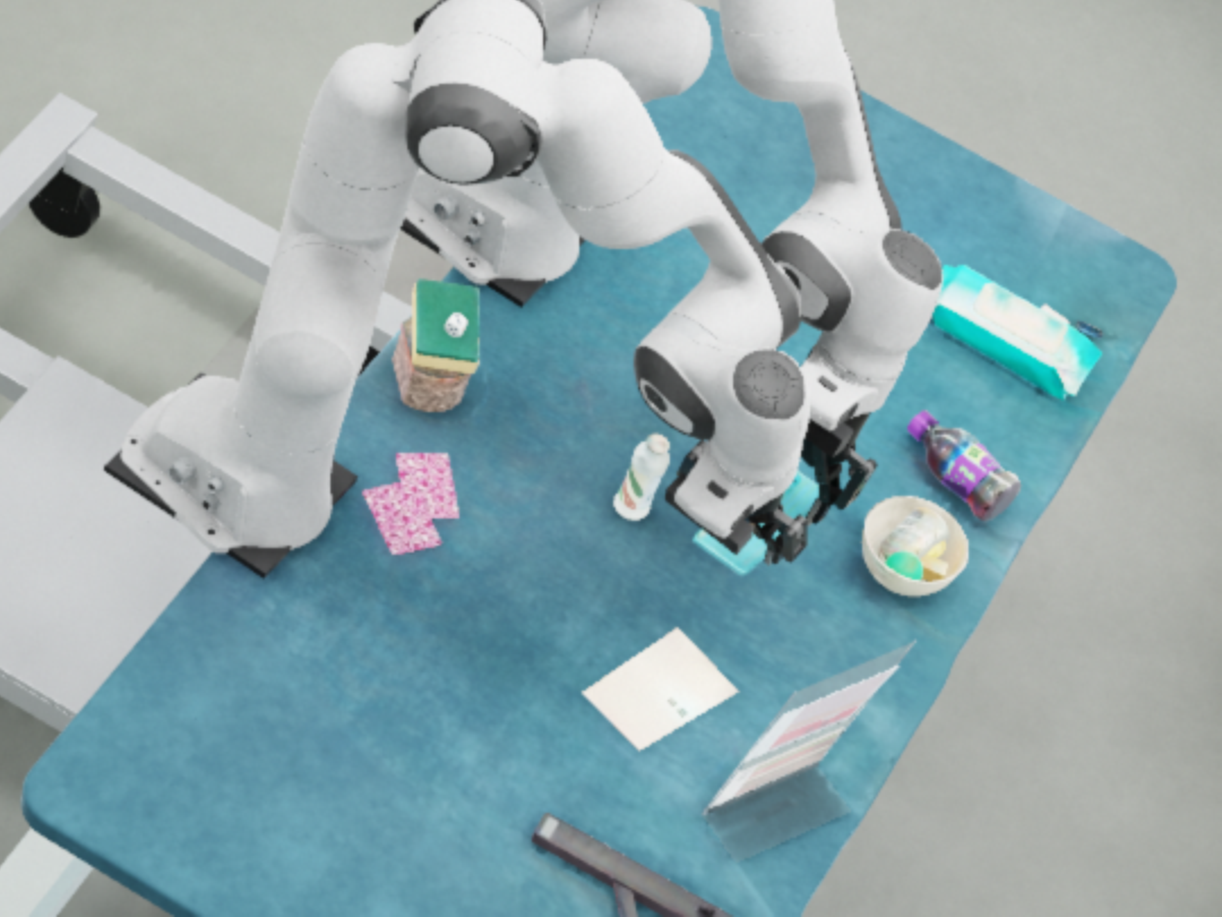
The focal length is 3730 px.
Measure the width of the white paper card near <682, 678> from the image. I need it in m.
It measures about 0.09 meters.
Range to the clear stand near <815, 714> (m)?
Looks like 3.60 meters.
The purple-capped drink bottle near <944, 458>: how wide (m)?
About 0.06 meters across.
